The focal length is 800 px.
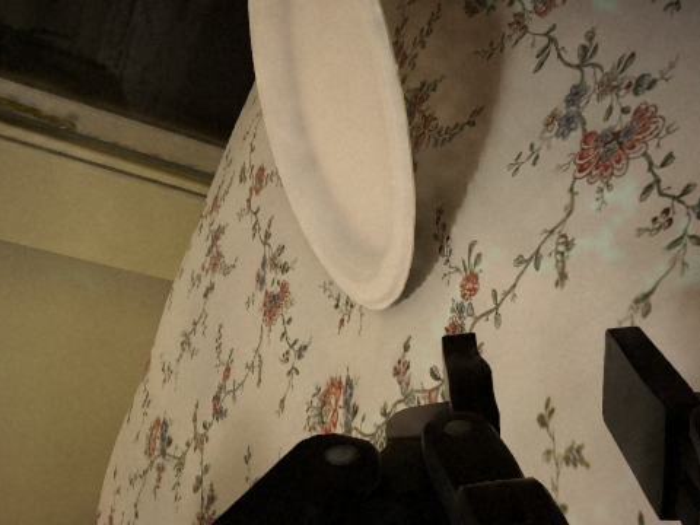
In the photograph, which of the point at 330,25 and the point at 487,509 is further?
the point at 330,25

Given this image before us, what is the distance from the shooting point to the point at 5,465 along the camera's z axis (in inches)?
41.28

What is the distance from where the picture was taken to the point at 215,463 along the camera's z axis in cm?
63.9

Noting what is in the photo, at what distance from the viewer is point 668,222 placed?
29.2 cm

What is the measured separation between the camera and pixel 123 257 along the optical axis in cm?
97.9

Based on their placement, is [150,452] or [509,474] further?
[150,452]

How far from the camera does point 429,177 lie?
44.4cm

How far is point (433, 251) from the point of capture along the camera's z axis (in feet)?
1.38

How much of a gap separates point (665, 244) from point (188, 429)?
0.52 m

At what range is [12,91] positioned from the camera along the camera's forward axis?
92.1cm

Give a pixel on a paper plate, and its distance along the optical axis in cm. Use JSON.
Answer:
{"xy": [358, 210], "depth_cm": 49.9}

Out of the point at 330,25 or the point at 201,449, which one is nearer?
the point at 330,25

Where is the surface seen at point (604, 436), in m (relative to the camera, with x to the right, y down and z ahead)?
(0.093, 0.064, 0.292)

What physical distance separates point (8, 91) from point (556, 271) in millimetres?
781

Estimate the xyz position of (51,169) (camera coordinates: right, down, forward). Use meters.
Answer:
(-0.338, -0.105, 0.914)

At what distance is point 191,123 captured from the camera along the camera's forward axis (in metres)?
1.02

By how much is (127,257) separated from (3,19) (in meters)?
0.30

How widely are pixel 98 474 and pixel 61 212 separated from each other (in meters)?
0.38
